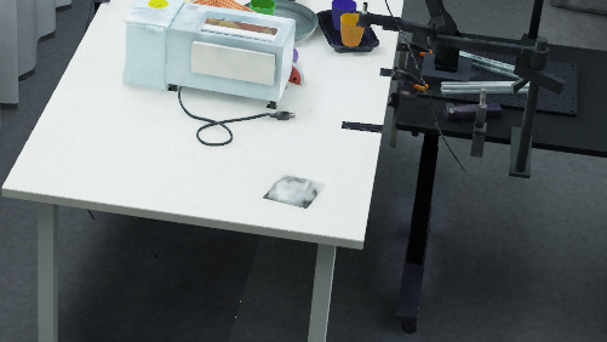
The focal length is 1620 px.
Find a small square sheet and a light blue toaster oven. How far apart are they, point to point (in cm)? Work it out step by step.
Small square sheet: pixel (299, 197), depth ~ 409.2 cm
Light blue toaster oven: pixel (238, 64), depth ~ 441.6 cm
Gap in the image plane ~ 37.7 cm
Depth gap = 441.6 - 409.2 = 32.4 cm
Straight-line distance = sqrt(gap in the image plane**2 + depth gap**2) = sqrt(37.7**2 + 32.4**2) = 49.7 cm
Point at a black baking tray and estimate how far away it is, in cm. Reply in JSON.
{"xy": [366, 45], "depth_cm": 483.7}
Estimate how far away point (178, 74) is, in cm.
449.1
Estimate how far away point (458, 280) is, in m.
5.172
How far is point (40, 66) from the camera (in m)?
6.215
